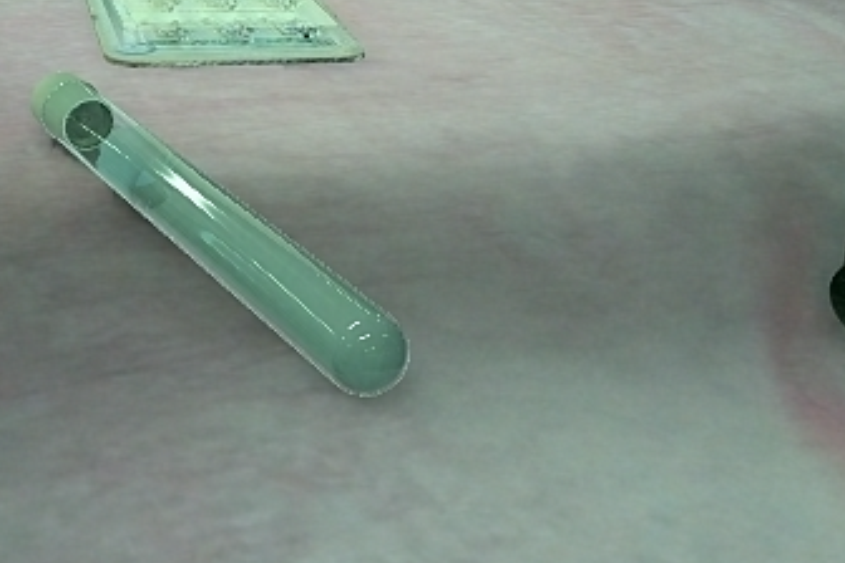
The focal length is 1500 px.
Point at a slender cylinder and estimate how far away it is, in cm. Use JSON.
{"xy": [187, 209], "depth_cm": 40.9}
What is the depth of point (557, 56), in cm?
63.6
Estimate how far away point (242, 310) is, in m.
0.392
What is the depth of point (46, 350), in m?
0.364
